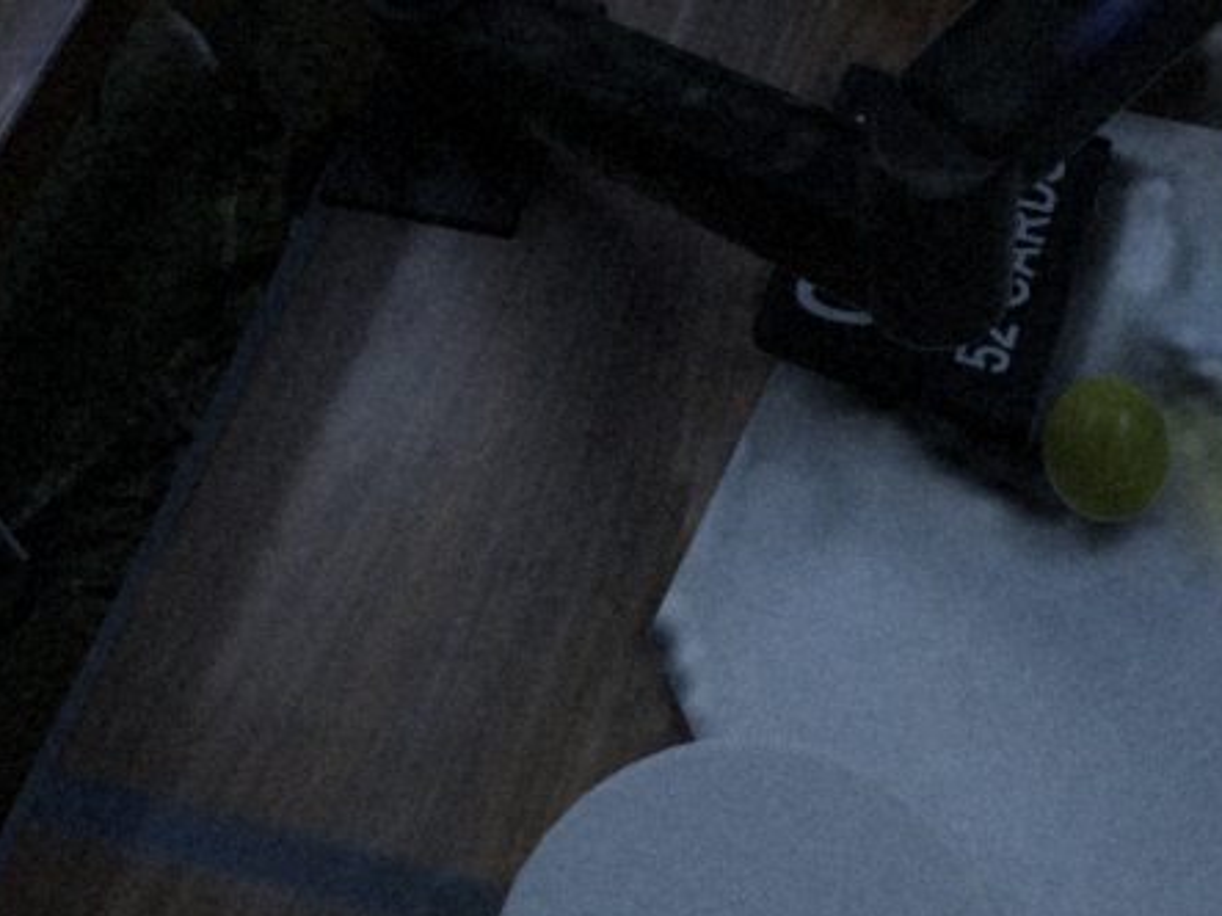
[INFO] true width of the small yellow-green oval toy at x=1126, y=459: 4 centimetres
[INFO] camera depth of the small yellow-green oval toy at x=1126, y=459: 56 centimetres
